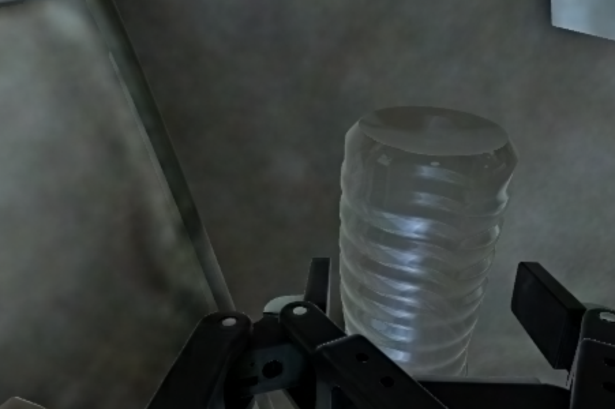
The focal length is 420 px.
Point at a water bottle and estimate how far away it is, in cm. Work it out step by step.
Position in the image: (431, 292)
Edges: (340, 226), (494, 254)
Apparent size = sqrt((494 - 340)**2 + (254 - 226)**2) = 157 px
Actual size ~ 5.5 cm
Depth = focal length * actual size / apparent size = 420 * 5.5 / 157 = 14.7 cm
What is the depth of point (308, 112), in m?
0.171
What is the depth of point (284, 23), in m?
0.139
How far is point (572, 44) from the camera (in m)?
0.183
